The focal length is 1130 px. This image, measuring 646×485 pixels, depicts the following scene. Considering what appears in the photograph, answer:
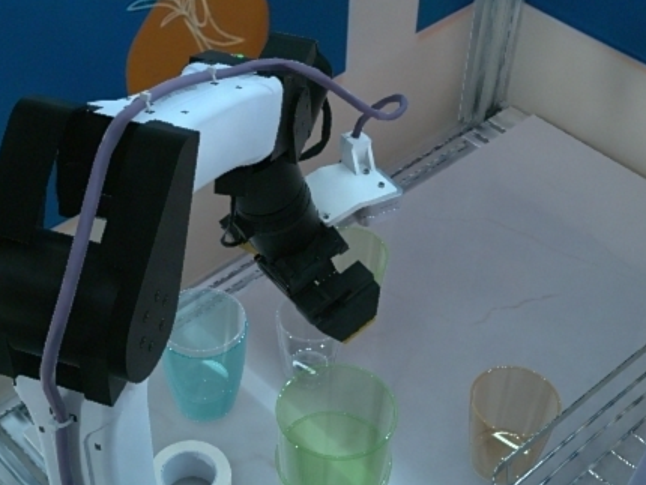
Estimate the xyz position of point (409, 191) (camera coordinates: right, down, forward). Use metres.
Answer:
(0.095, -0.056, 1.235)

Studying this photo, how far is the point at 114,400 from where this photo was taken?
556mm

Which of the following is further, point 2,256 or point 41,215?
point 41,215

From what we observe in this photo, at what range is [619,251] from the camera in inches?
46.35

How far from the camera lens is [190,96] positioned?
62.4 centimetres

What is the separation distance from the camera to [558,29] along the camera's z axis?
4.159ft

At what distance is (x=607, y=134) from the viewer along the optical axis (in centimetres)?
128.6

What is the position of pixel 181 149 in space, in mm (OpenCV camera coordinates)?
(-67, -44, 528)

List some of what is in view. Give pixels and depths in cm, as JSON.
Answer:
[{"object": "teal cup", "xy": [214, 388], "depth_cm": 94.6}, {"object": "tall green cup", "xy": [322, 440], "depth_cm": 84.0}]

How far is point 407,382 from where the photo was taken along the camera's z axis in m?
1.03

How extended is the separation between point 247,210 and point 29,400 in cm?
28.9

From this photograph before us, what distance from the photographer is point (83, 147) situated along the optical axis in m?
0.57

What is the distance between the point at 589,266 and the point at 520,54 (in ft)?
0.99

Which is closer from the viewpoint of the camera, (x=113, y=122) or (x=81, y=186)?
(x=113, y=122)

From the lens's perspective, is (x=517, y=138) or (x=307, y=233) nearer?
(x=307, y=233)

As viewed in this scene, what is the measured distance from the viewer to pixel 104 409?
1.853 feet

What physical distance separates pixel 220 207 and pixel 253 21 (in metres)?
0.20

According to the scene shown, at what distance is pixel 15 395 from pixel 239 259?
283mm
